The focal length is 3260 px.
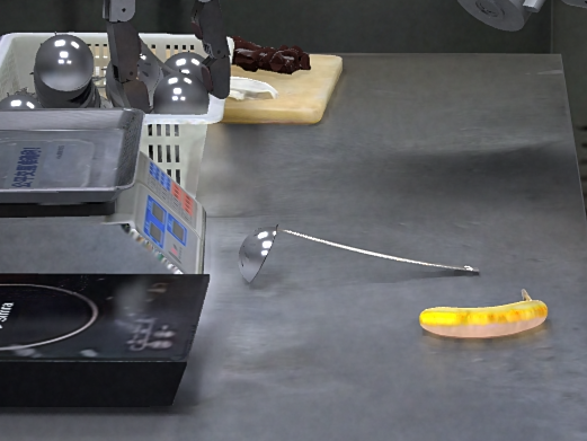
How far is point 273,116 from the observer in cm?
444.0

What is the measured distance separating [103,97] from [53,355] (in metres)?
1.016

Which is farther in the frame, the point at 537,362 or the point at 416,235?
the point at 416,235

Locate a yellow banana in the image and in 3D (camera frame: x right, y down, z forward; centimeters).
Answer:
(516, 319), at (24.7, 11.0, 360.7)

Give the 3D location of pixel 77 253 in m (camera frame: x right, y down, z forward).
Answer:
(-0.244, 0.037, 3.685)

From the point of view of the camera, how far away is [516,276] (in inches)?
150.25

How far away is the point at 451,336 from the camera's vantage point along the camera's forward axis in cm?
361.0

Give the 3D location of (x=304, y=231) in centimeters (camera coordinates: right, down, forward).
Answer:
(1.4, 1.4, 399.0)

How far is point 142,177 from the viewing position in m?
3.883

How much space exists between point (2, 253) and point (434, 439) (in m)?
0.621

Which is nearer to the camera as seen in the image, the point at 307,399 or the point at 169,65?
the point at 307,399

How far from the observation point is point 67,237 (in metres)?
3.681

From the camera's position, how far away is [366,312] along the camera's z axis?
370.0 centimetres

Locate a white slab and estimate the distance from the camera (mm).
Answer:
(257,90), 4490 mm

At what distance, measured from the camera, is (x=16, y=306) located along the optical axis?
3539 mm

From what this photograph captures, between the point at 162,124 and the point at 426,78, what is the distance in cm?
70.0

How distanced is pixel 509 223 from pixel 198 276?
1.763ft

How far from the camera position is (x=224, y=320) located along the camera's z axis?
12.072ft

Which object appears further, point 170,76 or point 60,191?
point 170,76
